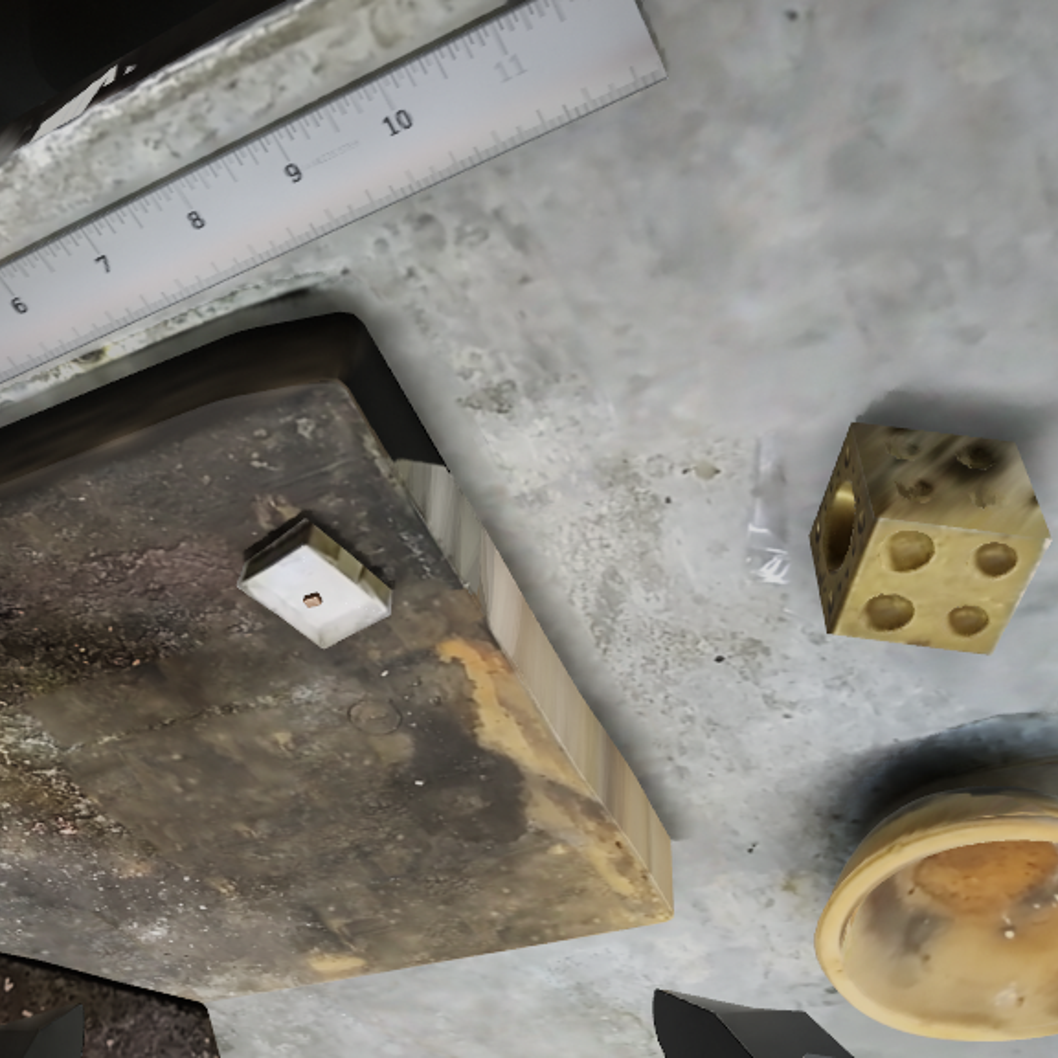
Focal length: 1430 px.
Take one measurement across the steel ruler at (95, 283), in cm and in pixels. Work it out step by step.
Real size ≈ 2.7 cm
Opposite edges: (71, 229), (117, 330)
Size in the image = √((117 - 71)² + (330 - 229)²) = 111 px
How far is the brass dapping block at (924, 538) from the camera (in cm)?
33.1
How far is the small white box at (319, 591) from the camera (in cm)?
34.6
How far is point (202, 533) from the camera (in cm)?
34.1
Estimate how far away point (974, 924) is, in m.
0.427
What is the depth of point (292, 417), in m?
0.315
